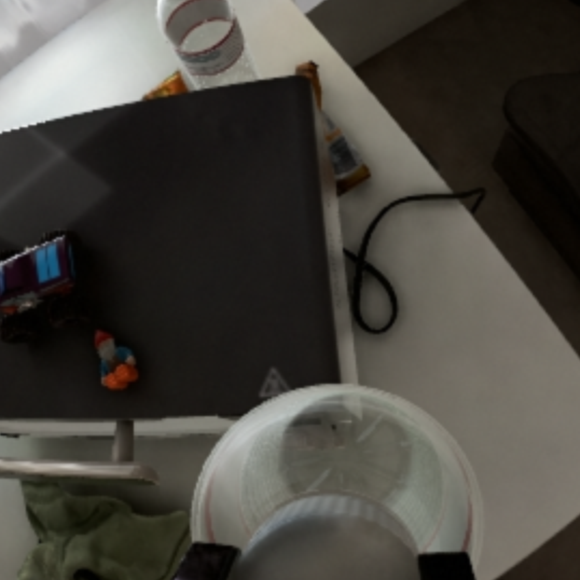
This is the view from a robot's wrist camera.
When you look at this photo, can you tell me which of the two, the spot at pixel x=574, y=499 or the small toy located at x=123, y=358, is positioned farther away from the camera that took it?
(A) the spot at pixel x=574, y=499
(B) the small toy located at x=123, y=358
(A)
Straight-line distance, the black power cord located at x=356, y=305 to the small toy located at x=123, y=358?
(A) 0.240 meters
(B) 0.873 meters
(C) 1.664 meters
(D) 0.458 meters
(A)
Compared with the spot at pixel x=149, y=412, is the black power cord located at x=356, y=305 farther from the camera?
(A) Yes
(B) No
(A)
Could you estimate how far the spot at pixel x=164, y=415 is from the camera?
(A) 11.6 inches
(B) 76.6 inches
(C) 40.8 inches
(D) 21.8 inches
(A)
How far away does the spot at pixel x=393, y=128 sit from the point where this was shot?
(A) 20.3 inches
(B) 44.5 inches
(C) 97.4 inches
(A)
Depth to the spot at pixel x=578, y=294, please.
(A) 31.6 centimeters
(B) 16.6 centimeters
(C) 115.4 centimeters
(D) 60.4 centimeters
(C)
